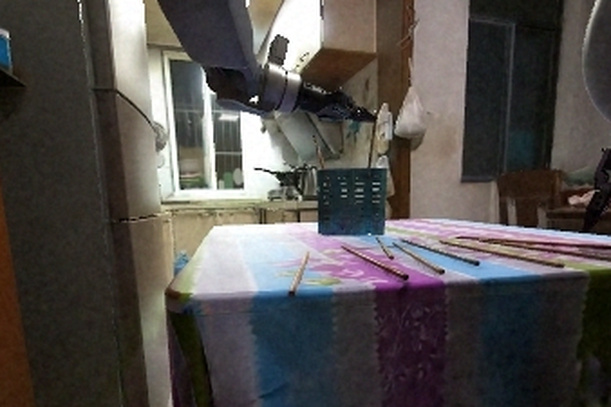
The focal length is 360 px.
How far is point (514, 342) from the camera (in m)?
0.39
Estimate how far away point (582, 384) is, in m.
0.42
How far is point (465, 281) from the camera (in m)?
0.37
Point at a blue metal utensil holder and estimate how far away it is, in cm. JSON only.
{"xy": [342, 212], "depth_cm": 75.1}
